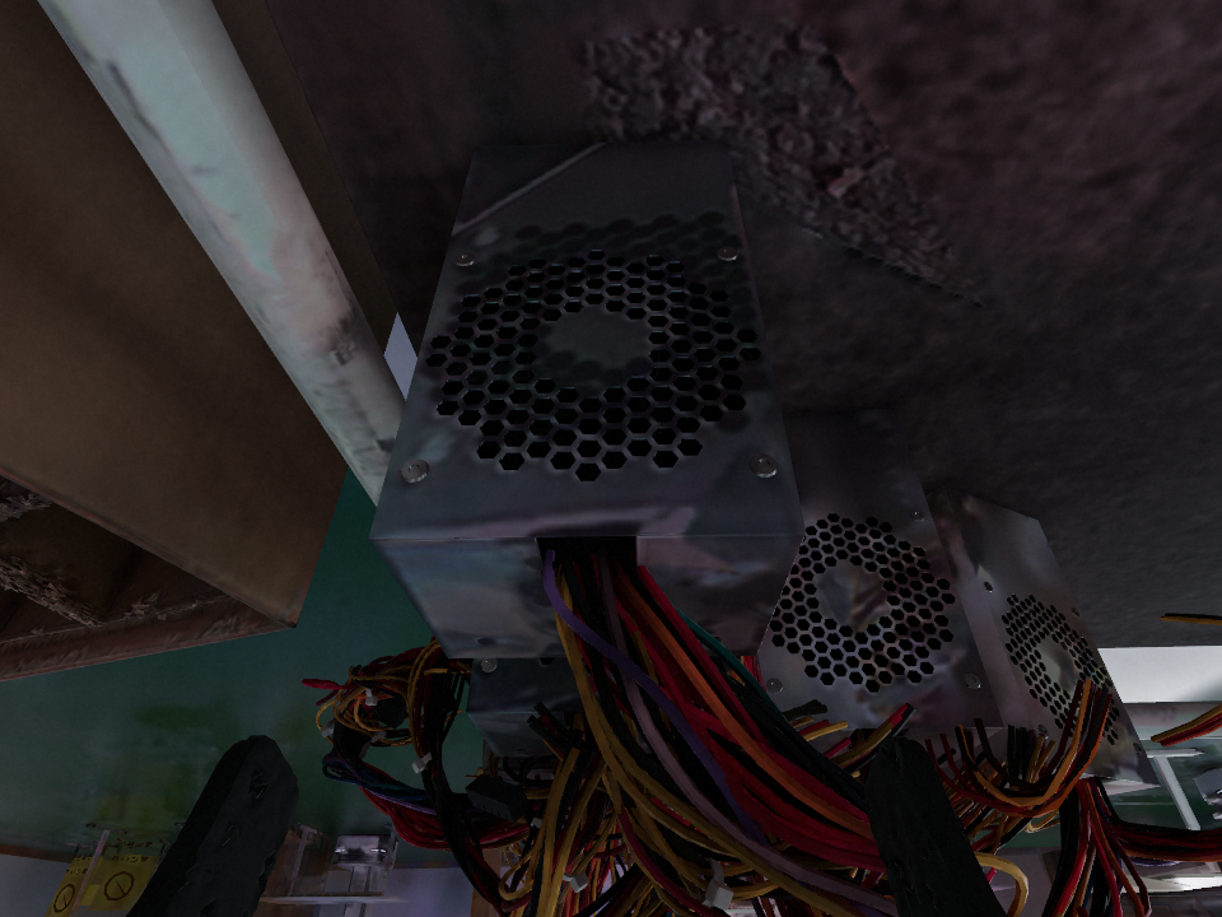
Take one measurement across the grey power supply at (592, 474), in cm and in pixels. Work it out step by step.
Real size: about 22.6 cm
Endpoints: (483, 146), (735, 901)
Size in the image = sqrt((735 - 483)^2 + (901 - 146)^2) = 796 px
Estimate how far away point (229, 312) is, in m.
0.28
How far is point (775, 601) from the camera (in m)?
0.14
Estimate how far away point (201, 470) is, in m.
0.25
